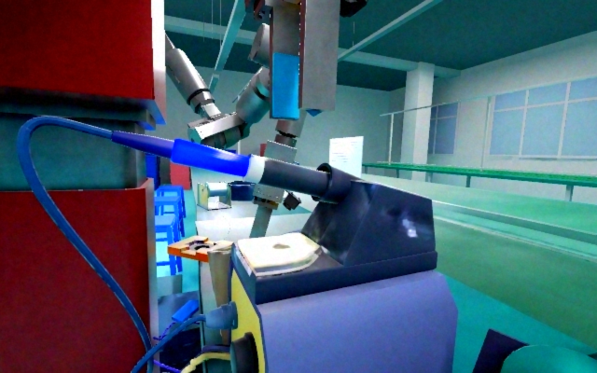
Prompt: closest to cam between the black soldering iron stand located at (391, 227) and the reel holder located at (219, 186)?
Response: black soldering iron stand

Prompt: Depth estimate for the spot at (303, 24), please. (in cm)
Response: 15.7

Prompt: Say whether the spot at (351, 152) is located less than 290 cm from the camera that shot this. Return a boolean.
Response: true

Prompt: Which of the blue cord located at (28, 126) and the white sponge located at (273, 252) is at the greater distance from the camera?
Response: white sponge

Prompt: Distance of the spot at (75, 157) from the lens, in cm?
Response: 27.7

Prompt: Depth difference? the spot at (520, 312) vs. the spot at (354, 254). (in cm)
Response: 14.7

Prompt: What's the as-the-crow-flies distance from the white sponge located at (273, 252) to the blue cord located at (28, 126), in cm?
Response: 14.8

Prompt: Along the viewing direction, how far away is the spot at (478, 283), in cm?
Response: 41.6

